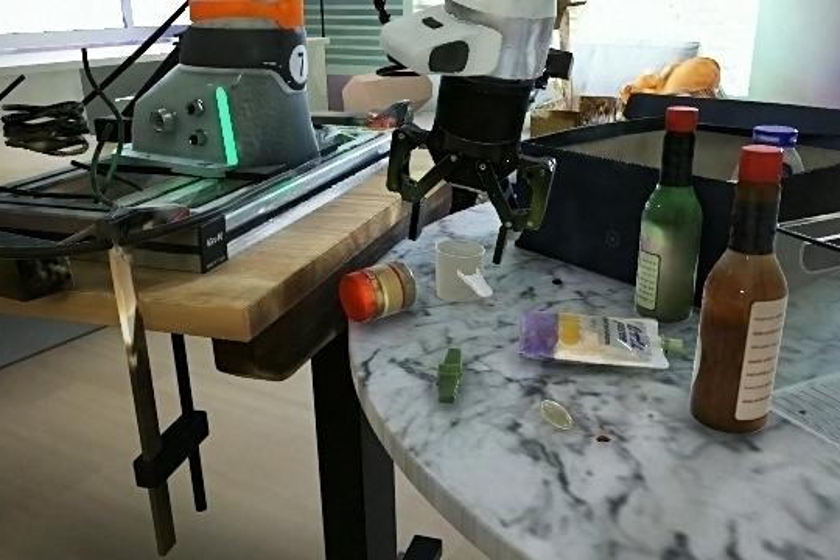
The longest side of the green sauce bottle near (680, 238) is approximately 15.8 cm.
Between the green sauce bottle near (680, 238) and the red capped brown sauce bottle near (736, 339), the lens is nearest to the red capped brown sauce bottle.
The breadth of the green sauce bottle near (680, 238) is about 4.8 cm.
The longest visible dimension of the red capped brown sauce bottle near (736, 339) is 15.9 cm.
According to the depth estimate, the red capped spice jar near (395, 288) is 65.7 cm from the camera.
